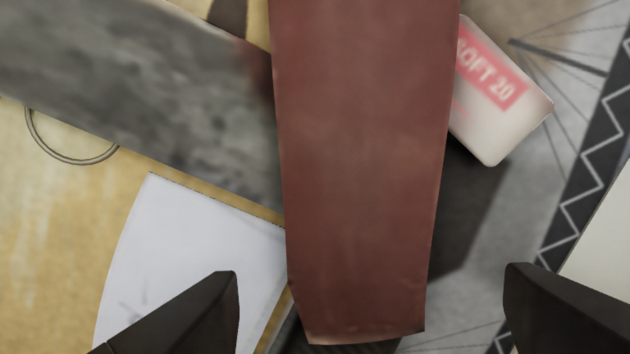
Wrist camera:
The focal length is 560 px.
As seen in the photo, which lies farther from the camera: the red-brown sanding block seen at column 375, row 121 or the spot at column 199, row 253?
The spot at column 199, row 253.

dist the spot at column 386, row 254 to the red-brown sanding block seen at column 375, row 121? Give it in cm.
3.1cm.

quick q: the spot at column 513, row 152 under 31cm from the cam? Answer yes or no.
Yes.

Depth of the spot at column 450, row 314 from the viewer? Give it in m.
0.153m.

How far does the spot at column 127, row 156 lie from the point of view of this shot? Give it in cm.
13.9cm.

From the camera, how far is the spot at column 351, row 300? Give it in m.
0.134m.

